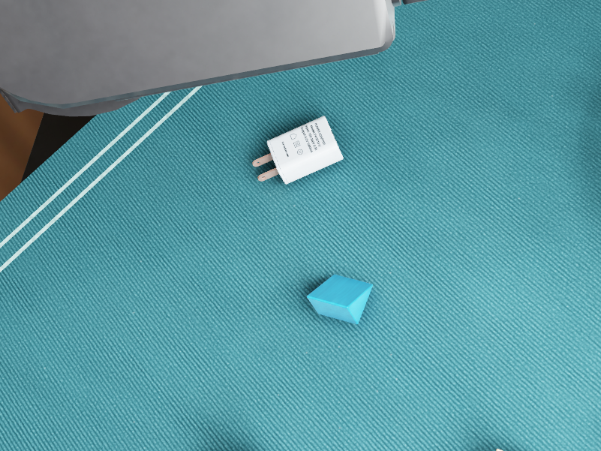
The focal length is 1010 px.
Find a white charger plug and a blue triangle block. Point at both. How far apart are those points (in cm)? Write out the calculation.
White charger plug: pixel (296, 149), depth ≈ 66.6 cm
Blue triangle block: pixel (327, 297), depth ≈ 60.8 cm
Difference in the image plane ≈ 9.8 cm
Depth difference = 66.6 - 60.8 = 5.8 cm
Total distance = √(difference in the image plane² + depth difference²) = √(9.8² + 5.8²) = 11.4 cm
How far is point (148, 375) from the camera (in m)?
0.637
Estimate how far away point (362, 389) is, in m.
0.602
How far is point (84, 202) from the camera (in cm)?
70.8
